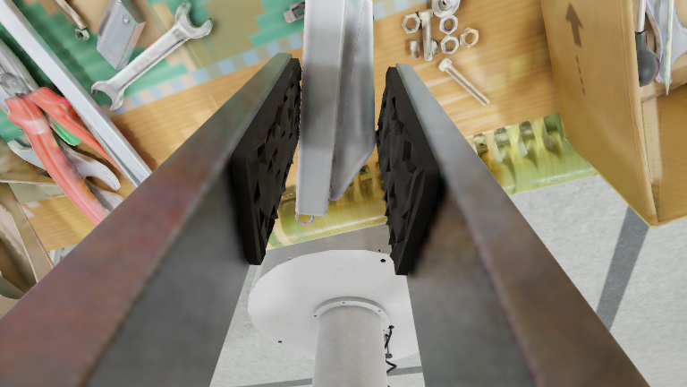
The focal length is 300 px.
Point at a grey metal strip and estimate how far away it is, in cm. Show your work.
Position in the image: (321, 141)
Edges: (300, 110), (374, 114)
Span in the image = sqrt((374 - 300)^2 + (114 - 110)^2) = 74 px
Real span ≈ 2.1 cm
Depth = focal length * real span / span in the image = 300 * 2.1 / 74 = 8.5 cm
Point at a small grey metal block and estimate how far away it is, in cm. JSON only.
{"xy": [114, 22], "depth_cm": 20.5}
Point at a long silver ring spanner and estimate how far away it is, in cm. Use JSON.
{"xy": [72, 90], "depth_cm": 22.1}
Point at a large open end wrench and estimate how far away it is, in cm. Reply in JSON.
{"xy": [89, 168], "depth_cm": 27.9}
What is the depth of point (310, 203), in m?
0.102
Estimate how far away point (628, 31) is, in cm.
11.4
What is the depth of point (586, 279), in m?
1.069
